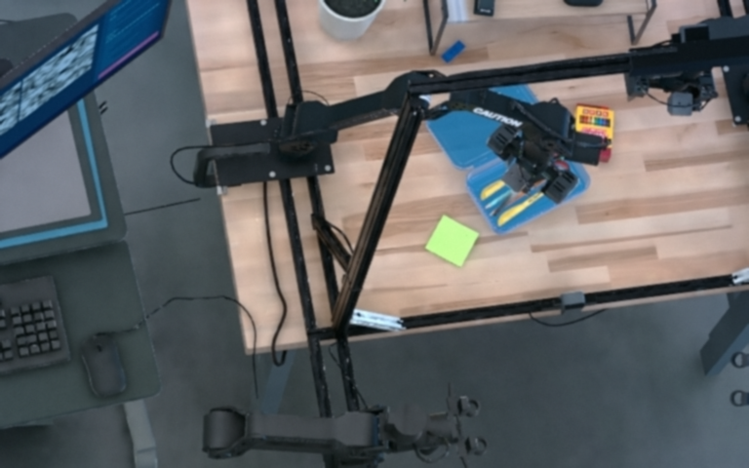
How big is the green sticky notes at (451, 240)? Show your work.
Physical size ≈ 7.4 cm
Endpoints: (434, 231), (469, 250)
Size in the image = √((469 - 434)² + (250 - 231)²) = 40 px
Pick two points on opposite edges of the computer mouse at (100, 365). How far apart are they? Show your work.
Physical size ≈ 5.9 cm
Endpoints: (87, 370), (119, 360)
Size in the image = √((119 - 87)² + (370 - 360)²) = 34 px
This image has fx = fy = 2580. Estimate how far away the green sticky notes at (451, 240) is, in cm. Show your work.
Distance from the camera = focal length × physical size / size in the image = 2580 × 7.4 / 40 = 477.3 cm
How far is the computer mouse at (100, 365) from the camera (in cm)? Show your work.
Distance from the camera = focal length × physical size / size in the image = 2580 × 5.9 / 34 = 447.7 cm
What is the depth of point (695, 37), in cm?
384.4
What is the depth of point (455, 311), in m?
4.763
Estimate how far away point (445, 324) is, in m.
4.768
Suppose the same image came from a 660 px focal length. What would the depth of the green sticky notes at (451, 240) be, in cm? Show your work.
Distance from the camera = focal length × physical size / size in the image = 660 × 7.4 / 40 = 122.1 cm
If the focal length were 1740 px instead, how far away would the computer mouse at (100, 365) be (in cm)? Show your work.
Distance from the camera = focal length × physical size / size in the image = 1740 × 5.9 / 34 = 301.9 cm
